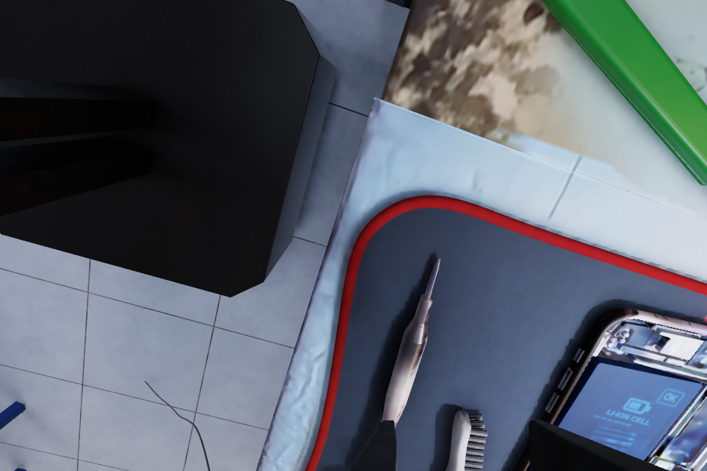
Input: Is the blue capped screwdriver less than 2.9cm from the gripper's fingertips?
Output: nope
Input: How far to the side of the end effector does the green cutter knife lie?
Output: right 6.8cm
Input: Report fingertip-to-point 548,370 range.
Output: 7.7cm
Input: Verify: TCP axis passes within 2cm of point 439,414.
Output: nope
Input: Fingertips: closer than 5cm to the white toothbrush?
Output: nope
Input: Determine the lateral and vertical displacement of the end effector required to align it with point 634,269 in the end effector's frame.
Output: right 7.6cm / up 3.6cm
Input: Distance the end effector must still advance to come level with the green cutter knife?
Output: 1.3cm
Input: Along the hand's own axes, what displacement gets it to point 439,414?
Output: right 0.6cm / down 3.3cm / forward 6.6cm
